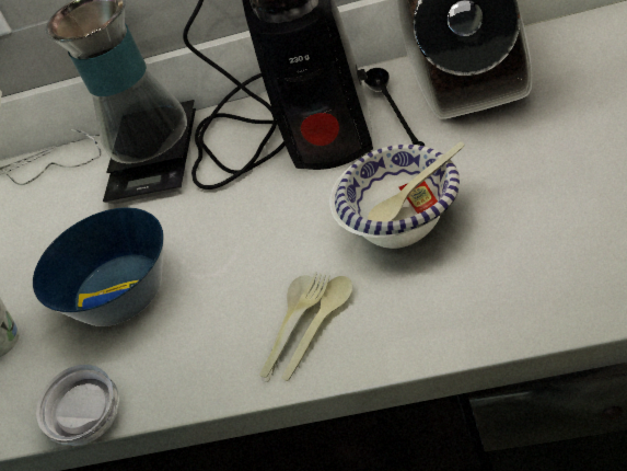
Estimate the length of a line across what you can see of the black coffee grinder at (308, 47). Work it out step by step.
Physical span ~ 12.1 cm
Edges: (259, 66), (346, 34)
Apparent span = sqrt((346 - 259)**2 + (66 - 34)**2) = 93 px
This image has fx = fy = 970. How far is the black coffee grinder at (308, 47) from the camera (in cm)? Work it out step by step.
Depth = focal length * physical span / apparent span = 970 * 12.1 / 93 = 126.2 cm
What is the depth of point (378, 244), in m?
1.164
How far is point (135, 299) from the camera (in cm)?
118.0
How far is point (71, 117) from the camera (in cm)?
151.1
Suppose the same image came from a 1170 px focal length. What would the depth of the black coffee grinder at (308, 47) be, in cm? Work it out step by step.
Depth = focal length * physical span / apparent span = 1170 * 12.1 / 93 = 152.2 cm
